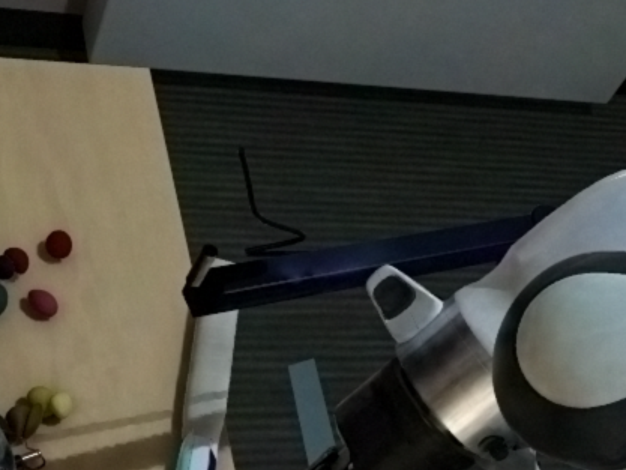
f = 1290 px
### How far would I have to move to get from the surface at (538,355) to the tennis racket at (209,361) in a straight line? Answer in a sentence.
The segment joining the surface at (538,355) and the tennis racket at (209,361) has a length of 21.9 inches.

### How long would a straight line from the surface at (107,392) to the surface at (404,228) be? Answer in a sentence.
Measured point to point, the surface at (107,392) and the surface at (404,228) are 53.5 inches apart.

### Let me know the depth of the tennis racket at (209,361). Answer in a sentence.
The estimated depth of the tennis racket at (209,361) from the camera is 43.4 inches.

### Is it the surface at (179,307) or the surface at (404,228) that's closer to the camera? Answer in a sentence.
Between the surface at (179,307) and the surface at (404,228), the lens is nearest to the surface at (179,307).

### Which object, the surface at (225,386) or the surface at (538,355), has more distance to the camera? Answer in a sentence.
Between the surface at (538,355) and the surface at (225,386), the one that lies farther from the camera is the surface at (225,386).

### the depth at the surface at (107,392)? Answer in a sentence.
The surface at (107,392) appears at a camera distance of 42.6 inches.

### Which lies at a shorter distance from the camera: the surface at (472,173) or the surface at (65,189)? Answer in a sentence.
Between the surface at (472,173) and the surface at (65,189), the one more in the foreground is the surface at (65,189).

